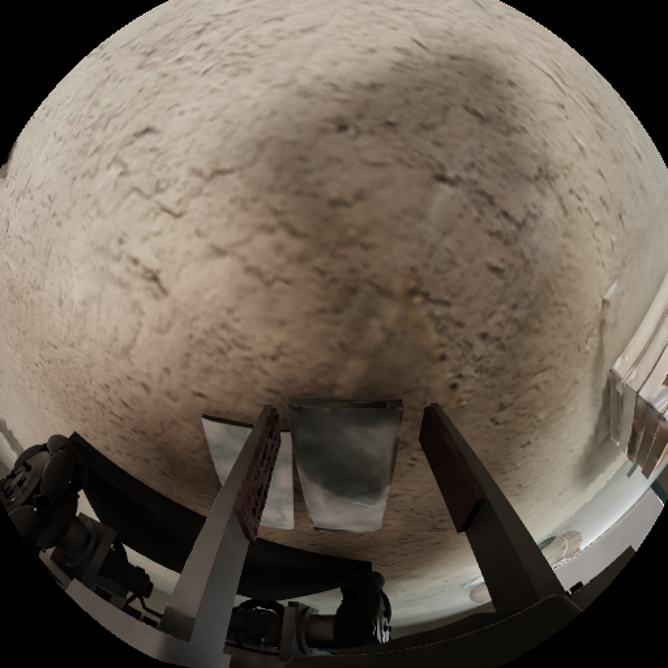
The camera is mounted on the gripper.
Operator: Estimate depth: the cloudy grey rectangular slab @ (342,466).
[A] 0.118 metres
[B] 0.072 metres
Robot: [A] 0.118 metres
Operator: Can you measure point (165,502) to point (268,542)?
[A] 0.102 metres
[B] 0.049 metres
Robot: [A] 0.102 metres
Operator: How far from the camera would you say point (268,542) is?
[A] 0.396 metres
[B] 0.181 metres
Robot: [B] 0.181 metres
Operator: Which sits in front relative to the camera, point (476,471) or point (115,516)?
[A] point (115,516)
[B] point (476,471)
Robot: [B] point (476,471)
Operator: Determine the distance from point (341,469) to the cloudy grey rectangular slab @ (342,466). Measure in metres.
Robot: 0.002 metres
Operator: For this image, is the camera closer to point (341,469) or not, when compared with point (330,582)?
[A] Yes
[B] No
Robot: [A] Yes
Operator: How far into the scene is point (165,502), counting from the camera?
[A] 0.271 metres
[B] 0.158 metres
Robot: [B] 0.158 metres
